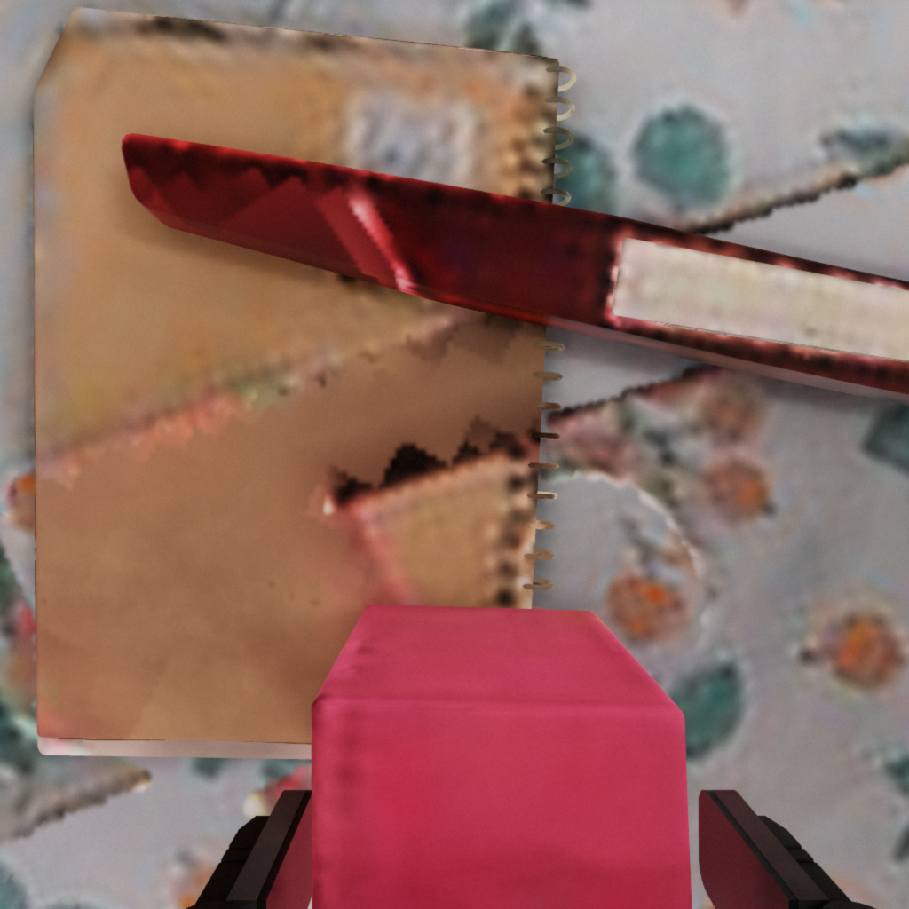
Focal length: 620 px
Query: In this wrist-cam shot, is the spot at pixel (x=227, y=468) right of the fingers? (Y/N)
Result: N
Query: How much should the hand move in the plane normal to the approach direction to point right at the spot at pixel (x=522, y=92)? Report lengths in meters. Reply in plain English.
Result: In the end effector's frame, pointing the fingers straight at the spot at pixel (x=522, y=92) calls for a shift of 0.008 meters to the right and 0.192 meters up.
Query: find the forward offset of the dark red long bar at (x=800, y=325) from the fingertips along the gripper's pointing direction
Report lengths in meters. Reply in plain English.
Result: Projected onto the approach axis, the distance from the fingertips to the dark red long bar at (x=800, y=325) comes to 0.029 meters.
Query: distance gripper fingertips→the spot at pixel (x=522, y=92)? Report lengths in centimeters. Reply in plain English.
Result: The straight-line distance between the gripper tips and the spot at pixel (x=522, y=92) is 19.5 centimeters.
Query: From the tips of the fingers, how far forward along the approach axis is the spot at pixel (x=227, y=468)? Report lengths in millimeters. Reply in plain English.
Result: The gripper's remaining advance to be level with the spot at pixel (x=227, y=468) is 37 millimeters.
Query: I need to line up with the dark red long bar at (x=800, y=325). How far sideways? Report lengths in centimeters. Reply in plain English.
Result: The lateral shift required before the jaws line up with the dark red long bar at (x=800, y=325) is 8.5 centimeters to the right.
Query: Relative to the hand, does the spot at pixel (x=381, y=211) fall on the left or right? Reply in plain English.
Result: To grasp the spot at pixel (x=381, y=211), the jaws have to slide left.
